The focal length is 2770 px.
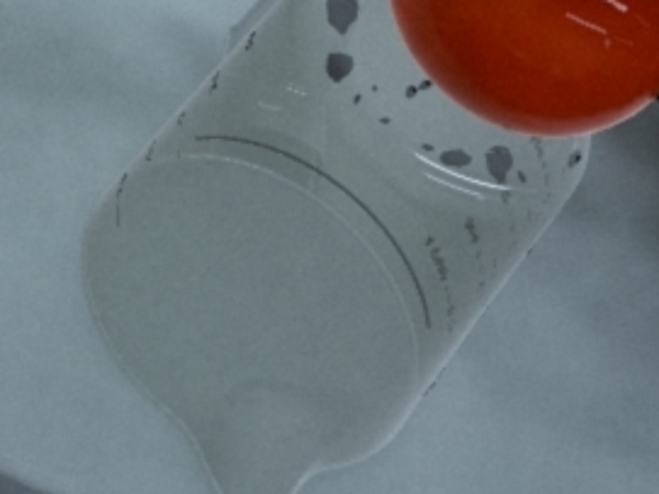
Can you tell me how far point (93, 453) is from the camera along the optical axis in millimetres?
549

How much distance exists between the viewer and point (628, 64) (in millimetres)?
501

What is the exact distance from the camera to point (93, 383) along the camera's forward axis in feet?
1.83

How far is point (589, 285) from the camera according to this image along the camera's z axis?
0.65 meters

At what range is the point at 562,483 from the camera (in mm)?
608

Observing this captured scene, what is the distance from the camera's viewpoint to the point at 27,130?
0.59 meters

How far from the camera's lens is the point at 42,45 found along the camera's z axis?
0.61m

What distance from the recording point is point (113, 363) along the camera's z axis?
0.56 m

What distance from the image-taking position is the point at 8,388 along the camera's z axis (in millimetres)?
548
